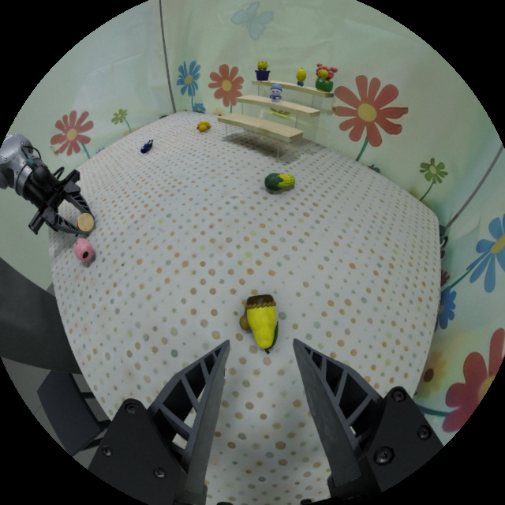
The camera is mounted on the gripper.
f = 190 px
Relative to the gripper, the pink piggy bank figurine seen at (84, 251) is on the left.
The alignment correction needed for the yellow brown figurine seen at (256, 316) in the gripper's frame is 0.002 m to the left and 0.018 m down.
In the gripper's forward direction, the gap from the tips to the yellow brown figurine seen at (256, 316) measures 0.057 m.
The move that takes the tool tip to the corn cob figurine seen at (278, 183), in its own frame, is 0.034 m to the right, 0.111 m up and 0.200 m forward.
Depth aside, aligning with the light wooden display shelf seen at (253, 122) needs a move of 0.003 m to the left and 0.260 m up.
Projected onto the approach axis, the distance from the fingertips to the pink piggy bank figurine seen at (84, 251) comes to 0.108 m.
